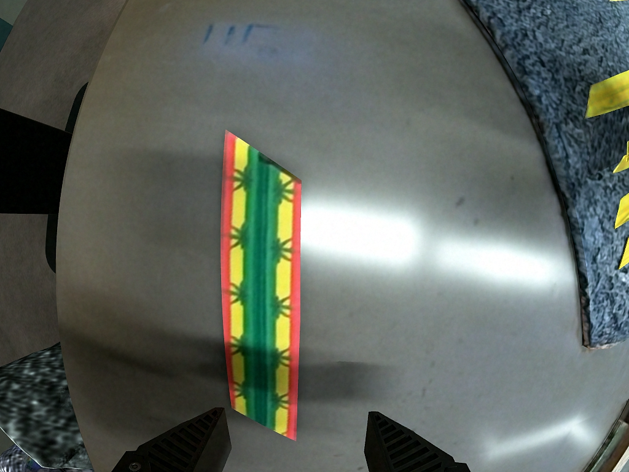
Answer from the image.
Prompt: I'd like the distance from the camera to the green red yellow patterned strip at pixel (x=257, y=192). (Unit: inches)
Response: 6.2in

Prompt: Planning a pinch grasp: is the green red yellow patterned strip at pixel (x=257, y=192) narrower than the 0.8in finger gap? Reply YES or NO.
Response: NO

